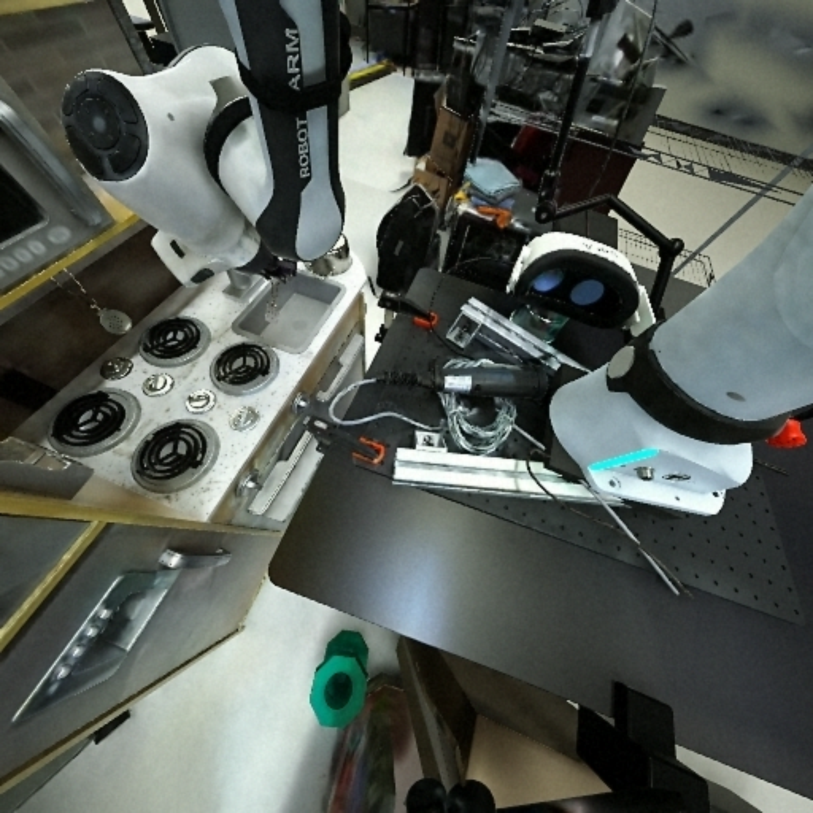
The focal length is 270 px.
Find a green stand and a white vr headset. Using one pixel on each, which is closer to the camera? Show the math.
Green stand: pixel (342, 662), depth ~ 65.5 cm
White vr headset: pixel (569, 272), depth ~ 44.1 cm
Compare the depths: 44.1 < 65.5
Closer to the camera: white vr headset
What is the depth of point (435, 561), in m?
0.335
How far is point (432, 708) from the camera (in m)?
0.263
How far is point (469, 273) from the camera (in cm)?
140.4
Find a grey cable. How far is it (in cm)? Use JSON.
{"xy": [456, 408], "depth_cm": 39.3}
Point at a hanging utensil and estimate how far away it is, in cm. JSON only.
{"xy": [119, 315], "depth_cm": 51.6}
